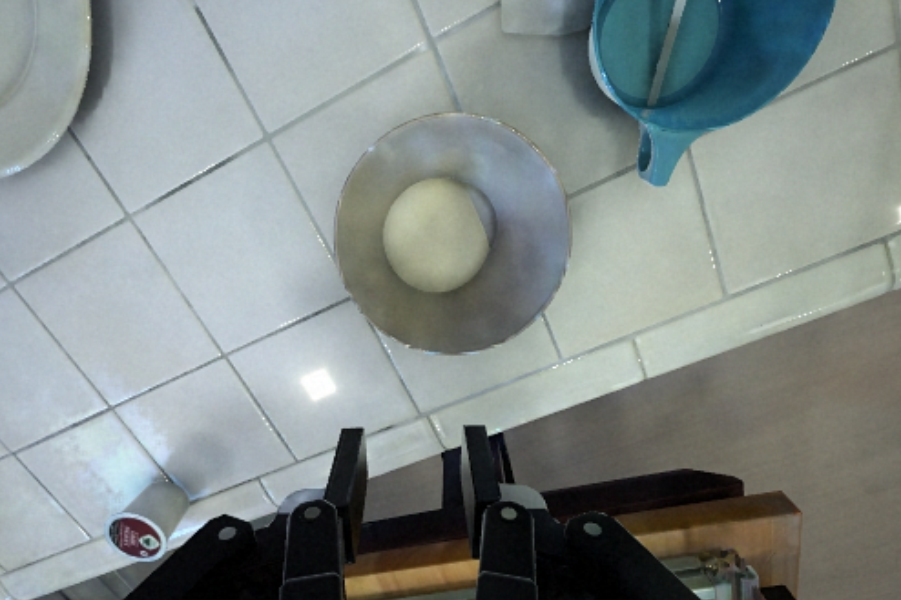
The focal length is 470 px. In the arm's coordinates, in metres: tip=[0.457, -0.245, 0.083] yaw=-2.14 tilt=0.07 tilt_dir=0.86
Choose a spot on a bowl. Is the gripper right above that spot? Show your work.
Bowl: at (476, 314)
Where the gripper would land: (432, 311)
Gap right in the image: about 0.027 m
Gap up in the image: about -0.001 m
Image right, in the arm's axes = (cos(yaw), sin(yaw)) = (cos(-2.14), sin(-2.14)) = (-0.539, -0.842)
Image up, in the arm's axes = (-sin(yaw), cos(yaw)) = (0.842, -0.539)
Move = gap right * image right + gap up * image up = 0.027 * (-0.539, -0.842) + (-0.001) * (0.842, -0.539) = (-0.015, -0.022) m
Goal = tip + move = (0.457, -0.245) + (-0.015, -0.022) = (0.442, -0.267) m
Length of the move = sqrt((-0.015)^2 + (-0.022)^2) = 0.027 m
Lined up (within 0.02 m)? 0.027 >= 0.02, so no
